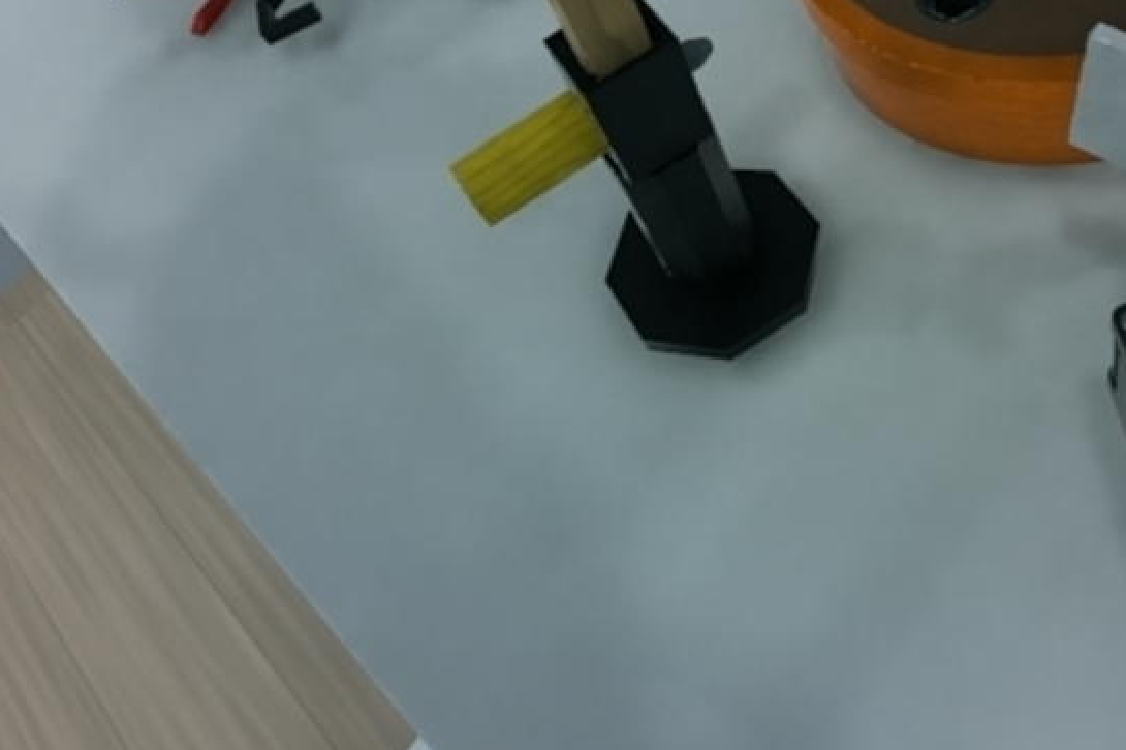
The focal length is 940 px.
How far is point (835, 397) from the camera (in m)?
0.21
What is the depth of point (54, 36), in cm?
39.2
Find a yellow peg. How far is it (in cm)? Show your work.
Position in the image: (496, 186)
Opposite edges: (510, 127), (550, 189)
Size in pixels = sqrt((550 - 510)**2 + (189 - 127)**2) = 74 px
Actual size ~ 1.4 cm
Distance from the camera = focal length * actual size / size in pixels = 940 * 1.4 / 74 = 17.8 cm
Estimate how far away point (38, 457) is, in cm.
131.6
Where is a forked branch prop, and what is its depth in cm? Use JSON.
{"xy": [593, 3], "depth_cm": 15.9}
